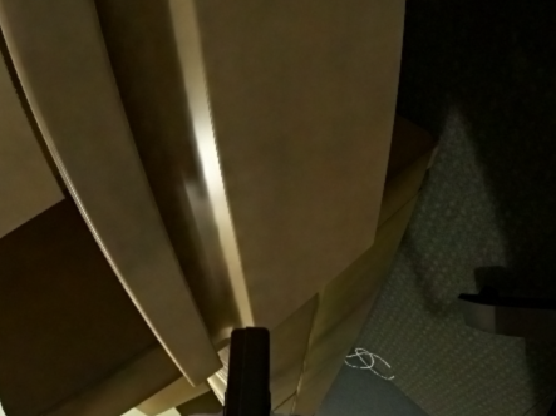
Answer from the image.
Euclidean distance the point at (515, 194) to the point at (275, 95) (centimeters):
56.2
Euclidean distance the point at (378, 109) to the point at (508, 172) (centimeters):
48.2
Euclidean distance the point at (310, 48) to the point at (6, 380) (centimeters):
36.5
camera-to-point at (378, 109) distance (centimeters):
14.7
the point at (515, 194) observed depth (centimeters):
51.0
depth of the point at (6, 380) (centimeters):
24.7
